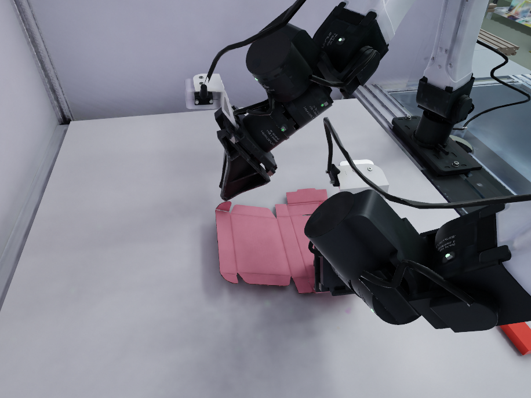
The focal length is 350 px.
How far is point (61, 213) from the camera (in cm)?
58.6
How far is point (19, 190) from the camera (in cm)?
61.7
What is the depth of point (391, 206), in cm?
61.3
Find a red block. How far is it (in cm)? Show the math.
Pixel: (526, 346)
Edges: (513, 343), (530, 329)
Apparent span = √((530 − 513)² + (343 − 329)²) = 22 px
Real span ≈ 2.8 cm
Depth = focal length × real span ÷ apparent span = 350 × 2.8 ÷ 22 = 44.5 cm
